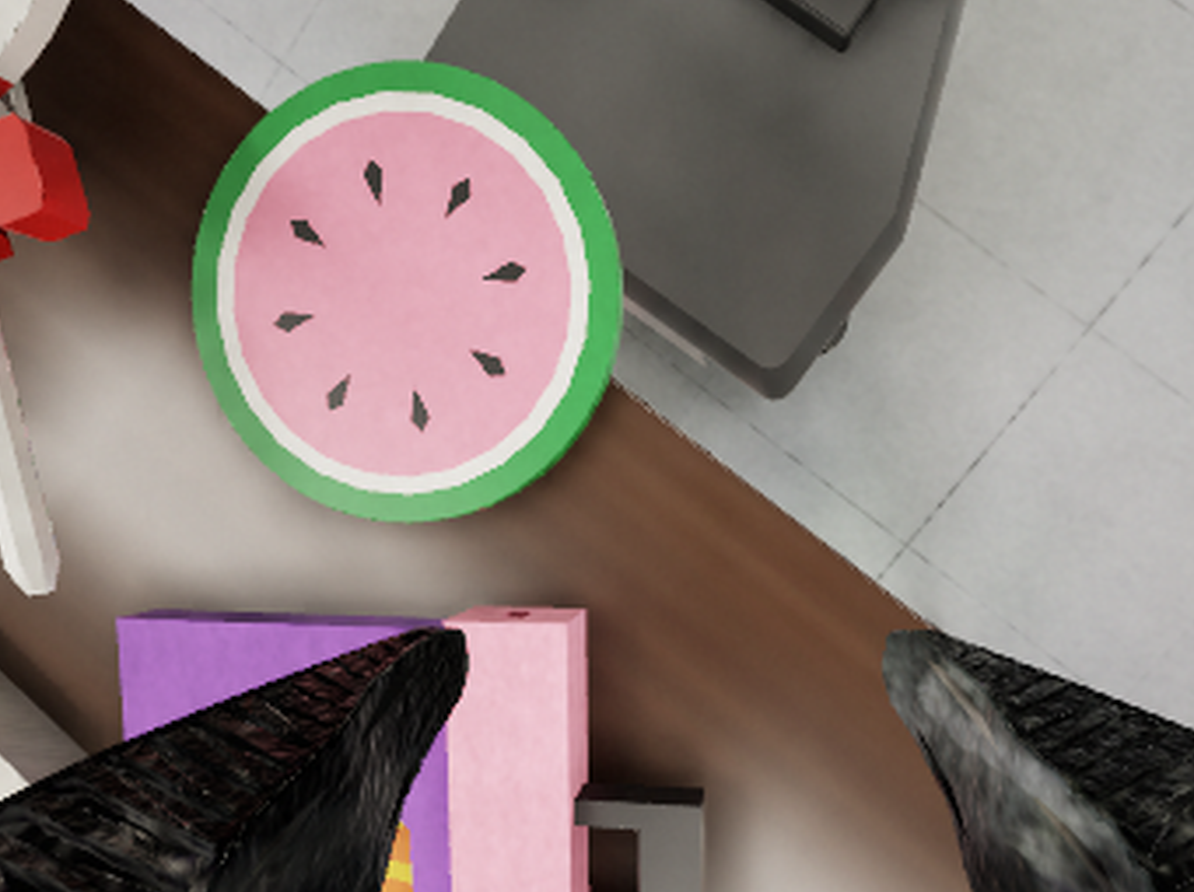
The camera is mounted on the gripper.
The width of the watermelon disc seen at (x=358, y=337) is 13.2 centimetres.
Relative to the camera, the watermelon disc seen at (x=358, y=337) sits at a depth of 21.2 centimetres.
